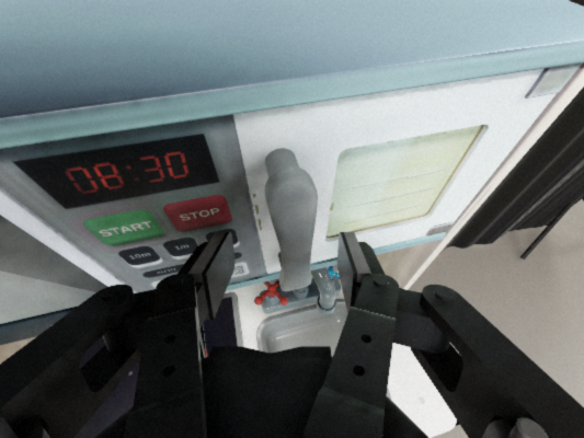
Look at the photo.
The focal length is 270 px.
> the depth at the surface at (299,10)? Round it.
5 inches
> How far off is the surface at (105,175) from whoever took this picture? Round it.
4 inches
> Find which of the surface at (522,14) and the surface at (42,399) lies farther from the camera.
the surface at (522,14)
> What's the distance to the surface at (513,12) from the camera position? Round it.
4 inches
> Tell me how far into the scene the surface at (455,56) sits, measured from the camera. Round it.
4 inches
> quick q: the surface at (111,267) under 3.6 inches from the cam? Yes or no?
no
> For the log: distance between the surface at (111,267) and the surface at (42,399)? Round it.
4 inches
